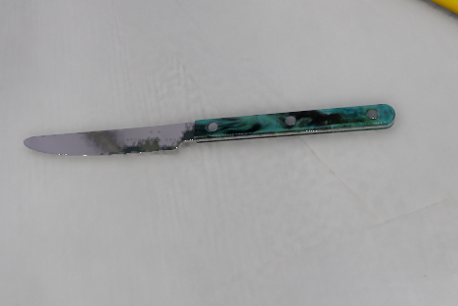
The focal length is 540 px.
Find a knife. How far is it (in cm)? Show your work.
Location: (273, 124)
Edge pixels: (34, 150), (395, 114)
Apparent size = sqrt((395 - 34)^2 + (150 - 114)^2) = 363 px
Actual size ≈ 22.3 cm
Distance = focal length * actual size / apparent size = 540 * 22.3 / 363 = 33.2 cm
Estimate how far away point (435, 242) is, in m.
0.272
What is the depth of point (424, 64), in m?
0.326
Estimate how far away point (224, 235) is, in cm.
29.6
